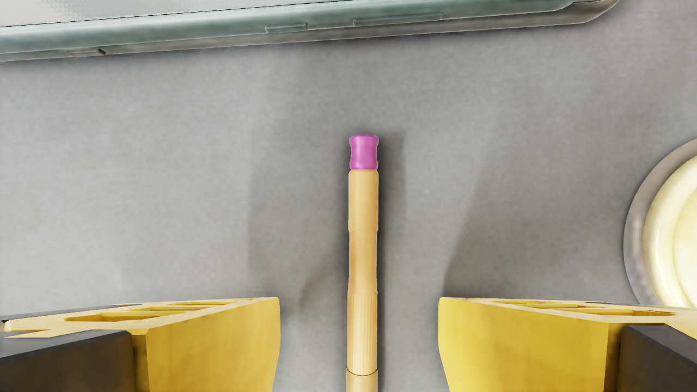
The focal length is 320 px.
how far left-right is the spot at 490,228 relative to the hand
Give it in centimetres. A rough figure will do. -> 4 centimetres to the right
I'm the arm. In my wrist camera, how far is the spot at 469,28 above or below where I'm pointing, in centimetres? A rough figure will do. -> 8 centimetres up
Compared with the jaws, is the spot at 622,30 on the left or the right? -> right
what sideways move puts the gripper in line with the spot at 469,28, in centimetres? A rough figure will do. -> 3 centimetres to the right
